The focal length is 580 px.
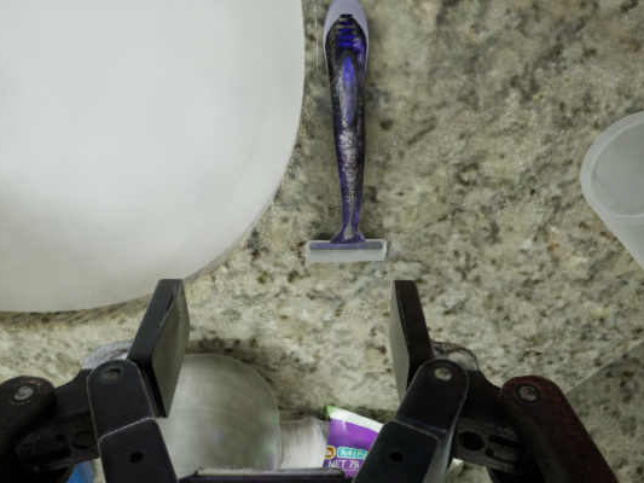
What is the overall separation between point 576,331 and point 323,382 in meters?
0.156

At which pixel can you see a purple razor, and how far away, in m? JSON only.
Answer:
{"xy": [349, 15], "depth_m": 0.237}

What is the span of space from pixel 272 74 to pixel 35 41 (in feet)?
0.593

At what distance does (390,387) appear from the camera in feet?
1.196

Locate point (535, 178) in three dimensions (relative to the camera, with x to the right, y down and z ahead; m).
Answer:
(0.107, -0.032, 0.289)

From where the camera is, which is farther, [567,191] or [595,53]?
[567,191]

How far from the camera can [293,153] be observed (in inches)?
11.05

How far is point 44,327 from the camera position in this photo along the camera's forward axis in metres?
0.333

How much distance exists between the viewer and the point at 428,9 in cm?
24.4

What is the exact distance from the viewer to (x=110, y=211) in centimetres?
41.7

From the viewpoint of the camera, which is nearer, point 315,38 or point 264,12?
point 315,38

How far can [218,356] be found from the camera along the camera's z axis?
327 mm

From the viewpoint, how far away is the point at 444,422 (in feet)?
0.405

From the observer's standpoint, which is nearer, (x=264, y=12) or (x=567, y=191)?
(x=567, y=191)

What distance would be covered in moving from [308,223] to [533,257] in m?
0.124

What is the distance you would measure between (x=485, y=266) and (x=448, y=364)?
18.9 cm

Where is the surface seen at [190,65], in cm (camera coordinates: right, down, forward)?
(-8.5, -11.3, 37.3)

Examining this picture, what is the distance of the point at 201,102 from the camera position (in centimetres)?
37.9
